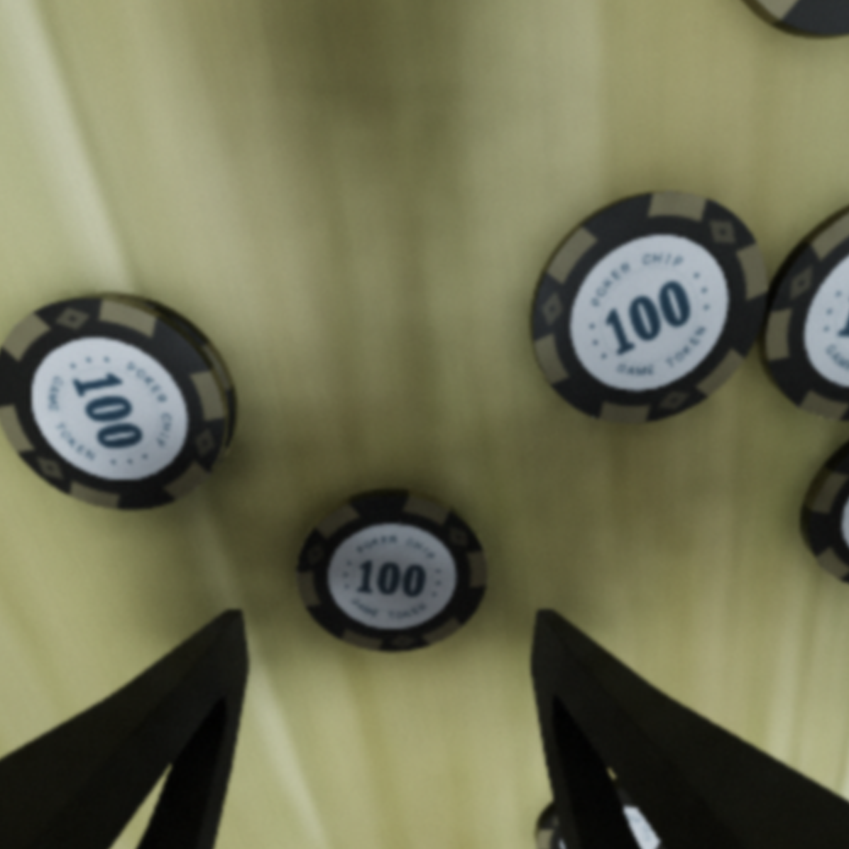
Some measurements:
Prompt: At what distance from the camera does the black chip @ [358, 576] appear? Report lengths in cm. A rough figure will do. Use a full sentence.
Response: The distance between the lens and the black chip @ [358, 576] is 13 cm.

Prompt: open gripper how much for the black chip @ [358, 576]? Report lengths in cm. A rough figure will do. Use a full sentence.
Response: The span of the black chip @ [358, 576] from edge to edge is 4 cm.

